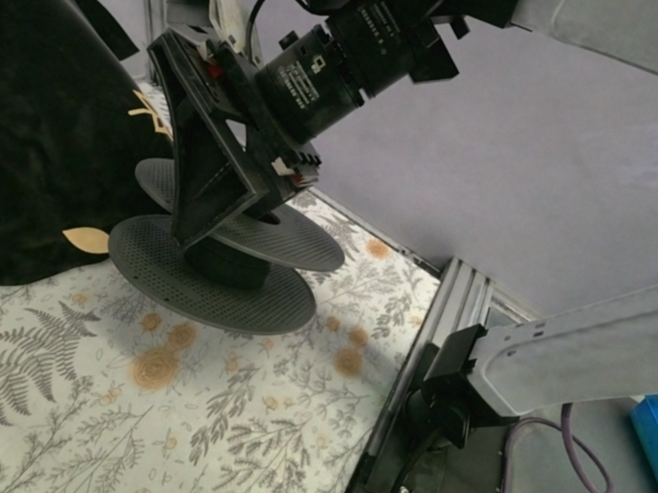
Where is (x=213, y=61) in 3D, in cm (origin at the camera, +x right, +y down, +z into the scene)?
(-6.9, -11.3, 20.6)

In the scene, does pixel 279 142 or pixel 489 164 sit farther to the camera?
pixel 489 164

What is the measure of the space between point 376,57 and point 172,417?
0.374 m

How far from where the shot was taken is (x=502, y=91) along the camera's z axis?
44.1 cm

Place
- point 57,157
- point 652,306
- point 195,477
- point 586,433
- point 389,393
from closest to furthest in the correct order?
point 652,306 < point 195,477 < point 57,157 < point 389,393 < point 586,433

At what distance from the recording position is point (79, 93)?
1.200 feet

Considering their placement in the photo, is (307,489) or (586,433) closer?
(307,489)

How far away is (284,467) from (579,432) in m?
0.421

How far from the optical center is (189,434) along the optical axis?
347 millimetres

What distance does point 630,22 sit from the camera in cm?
13.0

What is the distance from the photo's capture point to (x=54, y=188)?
0.370 metres

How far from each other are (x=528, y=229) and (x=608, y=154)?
14.9 centimetres

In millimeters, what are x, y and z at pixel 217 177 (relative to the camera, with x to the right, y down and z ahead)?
(-65, -41, 201)

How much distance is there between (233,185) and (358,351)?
12.45 inches

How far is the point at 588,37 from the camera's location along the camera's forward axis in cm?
14.0

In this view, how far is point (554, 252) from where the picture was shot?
20.66 inches

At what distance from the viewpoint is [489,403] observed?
0.926 ft
